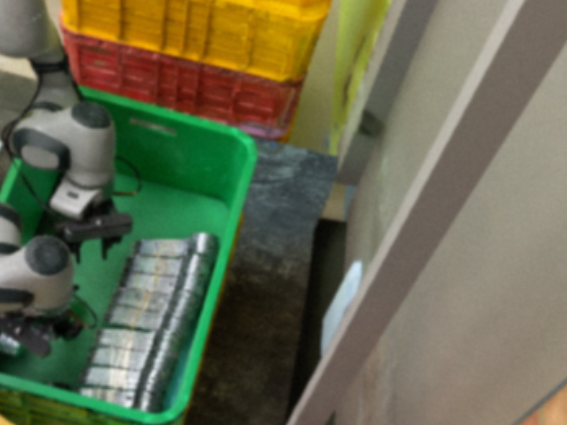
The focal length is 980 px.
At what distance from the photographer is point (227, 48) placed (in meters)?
2.376

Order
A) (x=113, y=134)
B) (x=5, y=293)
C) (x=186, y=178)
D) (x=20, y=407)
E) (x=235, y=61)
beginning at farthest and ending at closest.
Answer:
(x=235, y=61), (x=186, y=178), (x=20, y=407), (x=113, y=134), (x=5, y=293)

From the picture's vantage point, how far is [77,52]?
245.8 cm

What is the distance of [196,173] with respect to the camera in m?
2.121

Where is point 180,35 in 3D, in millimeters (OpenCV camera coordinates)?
(-250, -430, 2367)

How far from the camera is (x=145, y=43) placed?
241.0 centimetres

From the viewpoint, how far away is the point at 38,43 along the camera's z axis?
157.8 cm

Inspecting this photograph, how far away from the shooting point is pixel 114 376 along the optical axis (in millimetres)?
1934

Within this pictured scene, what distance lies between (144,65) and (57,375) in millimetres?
891

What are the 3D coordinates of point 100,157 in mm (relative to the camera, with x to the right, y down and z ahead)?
(-320, -97, 1707)

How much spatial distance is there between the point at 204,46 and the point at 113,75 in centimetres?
29.9

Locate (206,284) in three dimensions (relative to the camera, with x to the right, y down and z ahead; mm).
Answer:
(-163, 151, 2056)

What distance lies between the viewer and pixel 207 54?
2417mm

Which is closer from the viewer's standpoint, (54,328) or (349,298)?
(54,328)

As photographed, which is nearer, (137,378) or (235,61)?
(137,378)

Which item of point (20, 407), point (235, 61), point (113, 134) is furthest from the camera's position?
point (235, 61)

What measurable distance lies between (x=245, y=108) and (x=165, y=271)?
65.7 centimetres

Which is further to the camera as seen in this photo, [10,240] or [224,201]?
[224,201]

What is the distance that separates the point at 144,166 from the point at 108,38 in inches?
17.19

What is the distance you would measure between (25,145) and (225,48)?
0.798 meters

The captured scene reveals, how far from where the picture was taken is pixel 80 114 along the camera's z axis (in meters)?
1.678

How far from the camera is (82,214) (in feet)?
5.708

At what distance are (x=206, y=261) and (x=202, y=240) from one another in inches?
1.94
